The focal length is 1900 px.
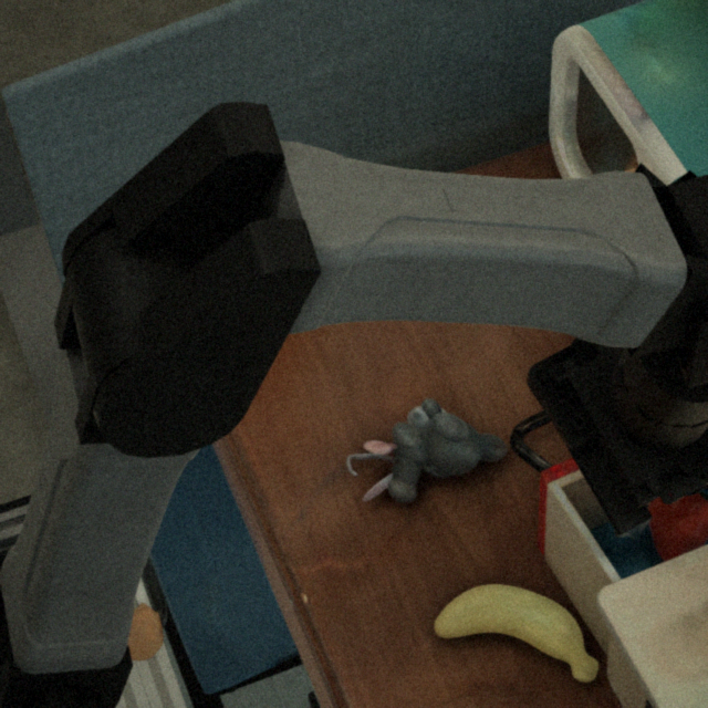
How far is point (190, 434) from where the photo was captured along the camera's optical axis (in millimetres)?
787

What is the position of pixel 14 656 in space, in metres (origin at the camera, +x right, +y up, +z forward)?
(-0.167, -0.149, 0.938)

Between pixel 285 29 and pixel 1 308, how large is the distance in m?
0.95

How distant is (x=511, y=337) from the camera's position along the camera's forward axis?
4.099 feet

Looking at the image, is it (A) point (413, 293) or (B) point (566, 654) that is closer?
(A) point (413, 293)

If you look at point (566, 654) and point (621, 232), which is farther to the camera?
point (566, 654)

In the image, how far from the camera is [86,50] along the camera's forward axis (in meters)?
2.36

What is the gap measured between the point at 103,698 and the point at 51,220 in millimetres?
407

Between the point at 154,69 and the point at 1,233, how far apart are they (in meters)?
0.95

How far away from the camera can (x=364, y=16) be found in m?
1.28

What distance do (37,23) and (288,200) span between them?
1718 millimetres

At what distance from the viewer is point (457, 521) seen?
1171mm

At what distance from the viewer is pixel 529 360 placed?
123.8 centimetres

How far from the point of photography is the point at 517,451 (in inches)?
45.20

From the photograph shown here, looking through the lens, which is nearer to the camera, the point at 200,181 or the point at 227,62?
the point at 200,181

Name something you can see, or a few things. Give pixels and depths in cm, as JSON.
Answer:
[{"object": "grey plush toy", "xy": [458, 447], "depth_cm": 116.6}, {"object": "yellow banana", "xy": [530, 614], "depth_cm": 110.2}]

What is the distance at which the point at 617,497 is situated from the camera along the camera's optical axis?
1011 mm

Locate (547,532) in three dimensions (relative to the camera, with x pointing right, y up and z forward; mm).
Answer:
(114, -105, 1124)
